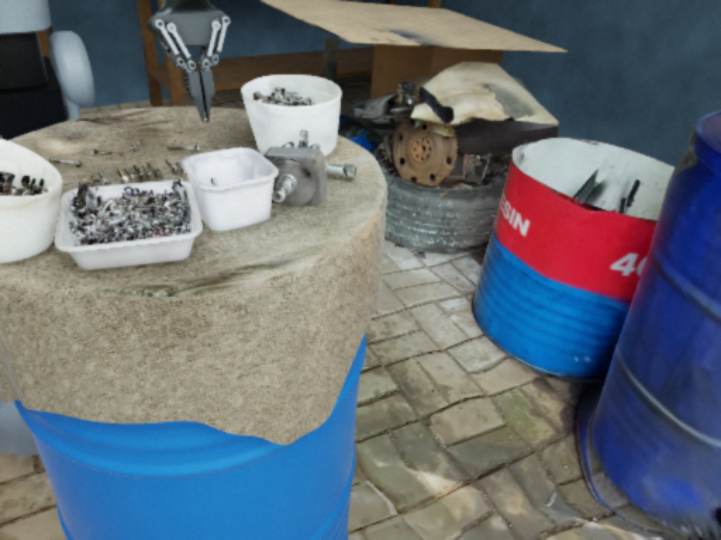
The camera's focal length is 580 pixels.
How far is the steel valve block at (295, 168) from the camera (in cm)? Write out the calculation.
Physical span ≈ 7.7 cm
Edge pixels: (295, 148), (295, 206)
Span in pixels = 206 − 148 = 58 px
Depth = focal length × physical span / span in pixels = 580 × 7.7 / 58 = 77.0 cm
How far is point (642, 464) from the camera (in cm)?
138.5
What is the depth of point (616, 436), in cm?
145.9
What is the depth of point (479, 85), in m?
2.099
